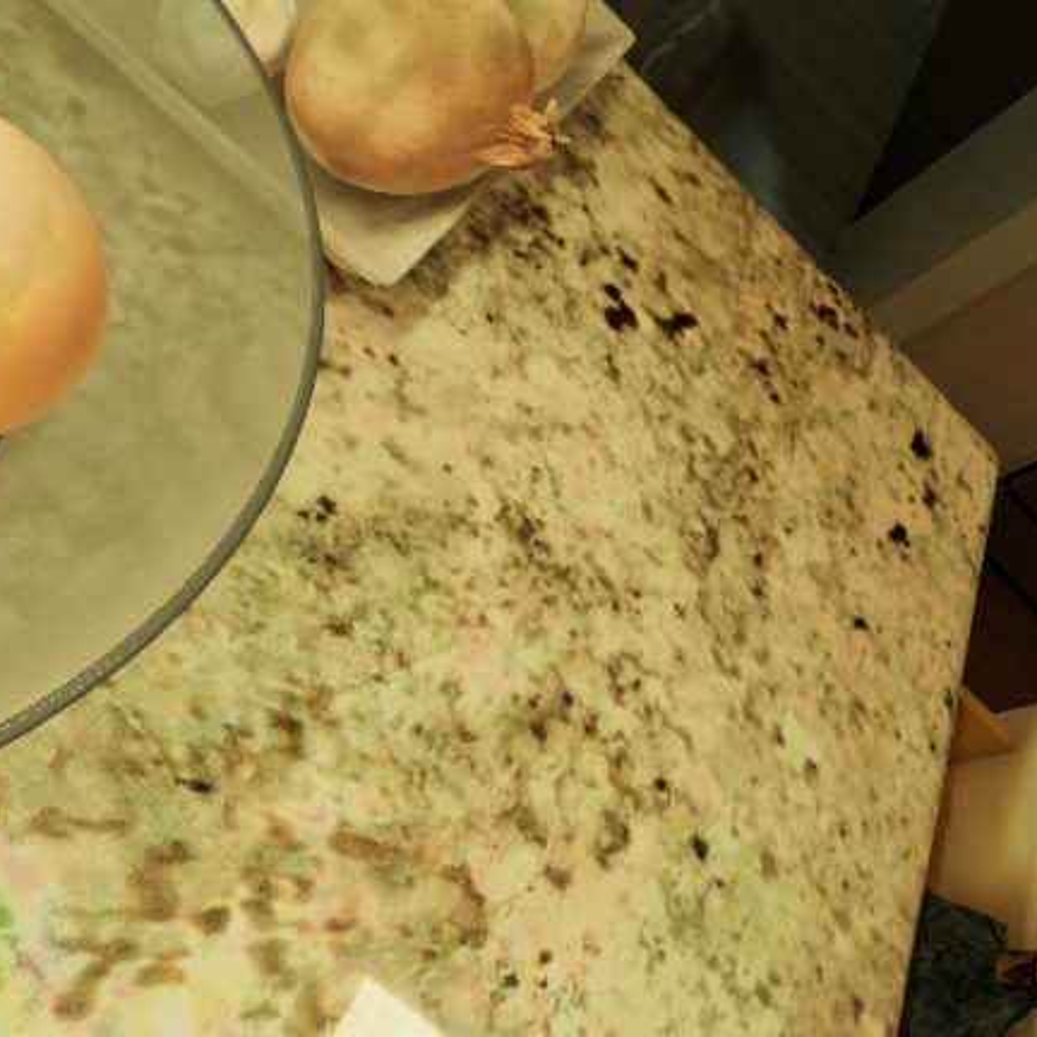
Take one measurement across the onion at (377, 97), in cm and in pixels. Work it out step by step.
Physical size: about 9.2 cm
Endpoints: (286, 97), (532, 97)
Size in pixels = 532 - 286 = 246 px
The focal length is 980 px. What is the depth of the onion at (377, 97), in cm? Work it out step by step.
Distance = focal length * physical size / size in pixels = 980 * 9.2 / 246 = 36.7 cm
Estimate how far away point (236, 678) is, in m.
0.314
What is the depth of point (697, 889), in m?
0.377
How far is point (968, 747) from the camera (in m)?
0.688
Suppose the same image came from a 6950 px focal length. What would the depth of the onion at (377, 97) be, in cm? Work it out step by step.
Distance = focal length * physical size / size in pixels = 6950 * 9.2 / 246 = 259.9 cm
